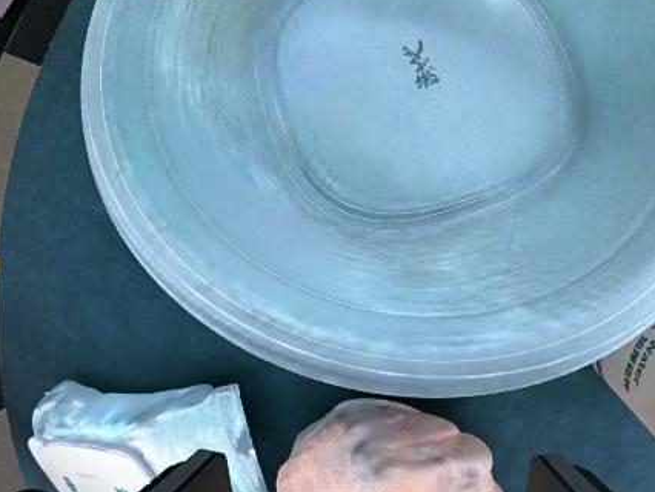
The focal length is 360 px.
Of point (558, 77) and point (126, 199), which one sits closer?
point (126, 199)

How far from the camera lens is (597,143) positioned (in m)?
0.137

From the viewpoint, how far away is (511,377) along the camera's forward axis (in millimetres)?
81

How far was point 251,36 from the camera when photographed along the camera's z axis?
0.175 metres

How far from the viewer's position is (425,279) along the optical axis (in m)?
0.133

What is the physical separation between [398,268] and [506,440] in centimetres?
13.9

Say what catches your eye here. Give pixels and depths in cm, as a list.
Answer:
- pink crumpled ball [362,480]: 11.1 cm
- blue basin [269,106]: 18.1 cm

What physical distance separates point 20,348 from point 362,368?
0.342 meters

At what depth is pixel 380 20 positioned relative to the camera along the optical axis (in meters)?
0.165

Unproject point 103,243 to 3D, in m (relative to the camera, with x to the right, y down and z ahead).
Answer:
(-0.151, -0.002, 0.209)

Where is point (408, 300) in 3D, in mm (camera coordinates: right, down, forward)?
(27, 19, 117)

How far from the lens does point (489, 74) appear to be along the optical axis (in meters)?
0.158

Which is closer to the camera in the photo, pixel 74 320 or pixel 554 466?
pixel 554 466

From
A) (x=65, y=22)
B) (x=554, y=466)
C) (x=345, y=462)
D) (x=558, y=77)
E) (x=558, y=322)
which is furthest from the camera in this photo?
(x=65, y=22)

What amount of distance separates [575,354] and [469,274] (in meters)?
0.057

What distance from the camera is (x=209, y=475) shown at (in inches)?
3.01

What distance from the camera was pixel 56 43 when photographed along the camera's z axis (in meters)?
0.210

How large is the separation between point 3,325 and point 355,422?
1.133ft
